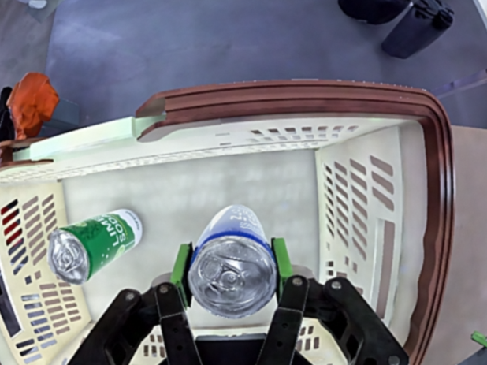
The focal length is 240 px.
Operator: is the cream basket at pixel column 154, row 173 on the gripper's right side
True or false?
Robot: False
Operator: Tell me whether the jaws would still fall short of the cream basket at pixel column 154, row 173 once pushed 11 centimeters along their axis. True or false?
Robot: True
